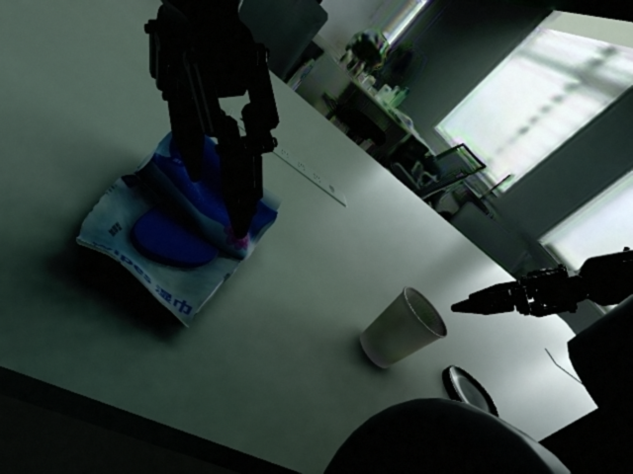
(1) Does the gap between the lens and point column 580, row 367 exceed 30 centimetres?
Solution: No
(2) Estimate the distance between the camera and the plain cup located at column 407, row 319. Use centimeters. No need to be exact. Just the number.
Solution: 46
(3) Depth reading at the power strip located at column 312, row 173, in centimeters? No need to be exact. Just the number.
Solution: 83
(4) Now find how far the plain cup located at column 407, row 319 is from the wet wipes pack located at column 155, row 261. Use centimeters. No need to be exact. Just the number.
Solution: 28
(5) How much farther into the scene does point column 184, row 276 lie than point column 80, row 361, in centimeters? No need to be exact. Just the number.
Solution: 10
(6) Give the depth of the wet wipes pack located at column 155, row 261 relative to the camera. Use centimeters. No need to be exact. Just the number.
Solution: 35
